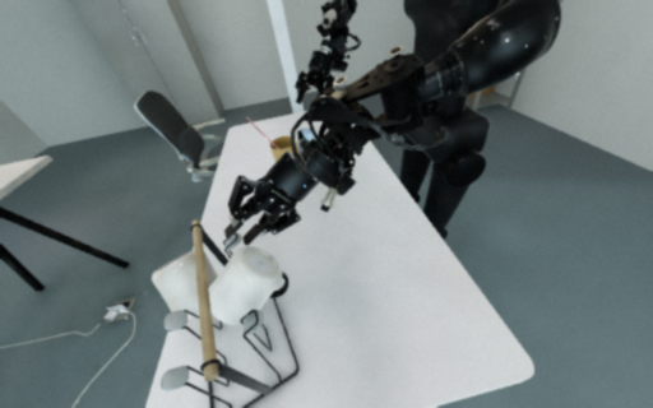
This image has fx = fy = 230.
Estimate the distance that separates the white mug at column 253, row 279 and the desk at column 63, row 240. Answer: ~168.9 cm
Camera distance of the white mug at column 253, row 279? Answer: ~33.7 cm
Could you estimate how far the chair at column 176, row 135 is from the camera? Answer: ~137.7 cm
